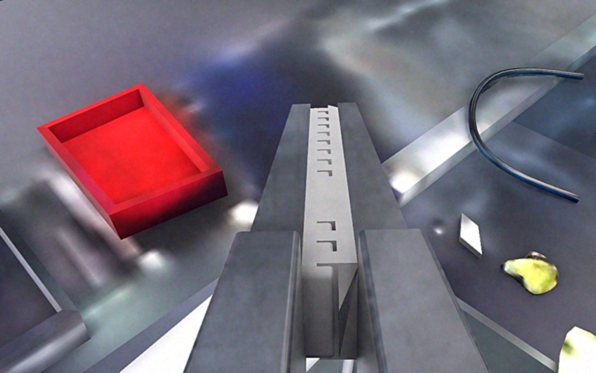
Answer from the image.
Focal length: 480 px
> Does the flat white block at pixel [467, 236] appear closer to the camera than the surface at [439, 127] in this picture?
yes
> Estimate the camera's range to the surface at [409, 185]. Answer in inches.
17.5 inches
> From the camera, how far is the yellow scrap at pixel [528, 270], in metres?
0.374 metres
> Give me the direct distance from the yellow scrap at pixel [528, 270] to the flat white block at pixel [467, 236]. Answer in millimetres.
52 millimetres
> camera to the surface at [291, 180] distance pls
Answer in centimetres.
6.2 centimetres
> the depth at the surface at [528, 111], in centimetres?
53.9 centimetres
